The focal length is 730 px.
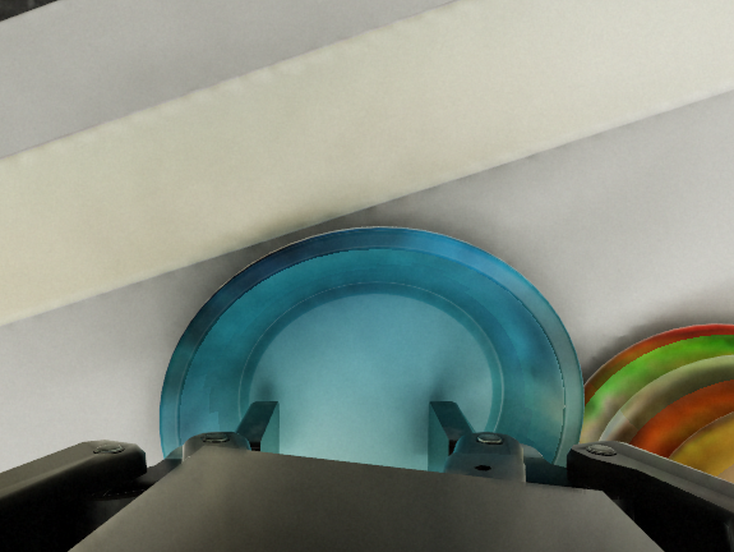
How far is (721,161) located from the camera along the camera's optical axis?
0.171m

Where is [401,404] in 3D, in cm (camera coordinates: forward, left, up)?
(18.2, -0.9, -3.2)

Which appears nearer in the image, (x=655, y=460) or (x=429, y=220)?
(x=655, y=460)

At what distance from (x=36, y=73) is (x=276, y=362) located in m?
0.086

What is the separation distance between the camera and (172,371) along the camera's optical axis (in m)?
0.166

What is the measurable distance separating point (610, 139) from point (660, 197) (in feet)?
0.061

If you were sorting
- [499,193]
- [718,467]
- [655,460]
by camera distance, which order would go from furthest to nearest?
[499,193] > [718,467] > [655,460]

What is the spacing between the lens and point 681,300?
0.180 meters

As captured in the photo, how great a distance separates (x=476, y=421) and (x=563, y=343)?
3.3 centimetres

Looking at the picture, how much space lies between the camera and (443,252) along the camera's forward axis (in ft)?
0.521

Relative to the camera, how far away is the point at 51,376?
183mm

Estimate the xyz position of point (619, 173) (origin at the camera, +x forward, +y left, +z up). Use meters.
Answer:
(0.171, -0.059, 0.024)

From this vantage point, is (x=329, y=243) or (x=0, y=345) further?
(x=0, y=345)

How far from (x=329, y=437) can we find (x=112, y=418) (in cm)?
5.6

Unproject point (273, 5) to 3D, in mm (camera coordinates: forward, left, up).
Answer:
(160, 20, 59)

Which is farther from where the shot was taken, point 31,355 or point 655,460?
point 31,355

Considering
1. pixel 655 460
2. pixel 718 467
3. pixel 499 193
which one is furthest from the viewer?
pixel 499 193

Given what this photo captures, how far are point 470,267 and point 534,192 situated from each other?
2.7 cm

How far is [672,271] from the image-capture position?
17.8 centimetres

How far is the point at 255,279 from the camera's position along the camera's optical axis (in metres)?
0.160

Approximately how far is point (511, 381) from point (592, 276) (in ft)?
0.106

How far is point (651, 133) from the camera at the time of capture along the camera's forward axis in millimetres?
169

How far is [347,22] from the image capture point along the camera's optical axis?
161mm
